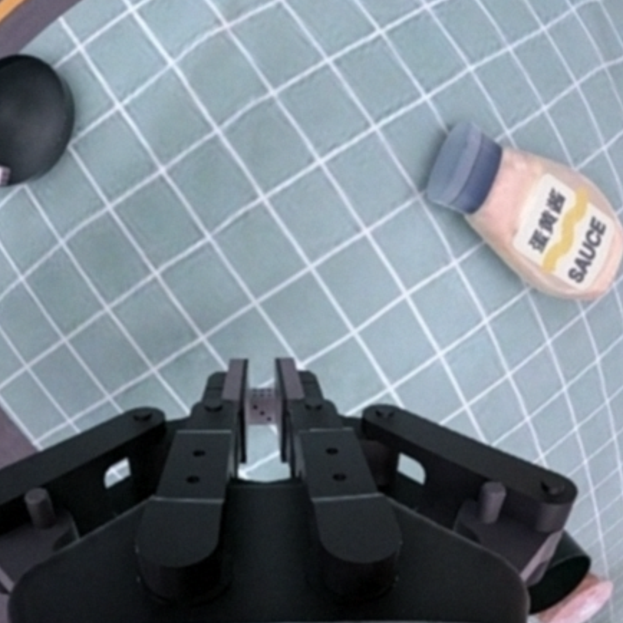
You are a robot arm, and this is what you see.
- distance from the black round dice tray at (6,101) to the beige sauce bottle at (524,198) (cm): 31
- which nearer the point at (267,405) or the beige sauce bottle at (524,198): point at (267,405)
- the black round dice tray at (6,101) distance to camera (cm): 20
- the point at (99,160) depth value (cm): 22
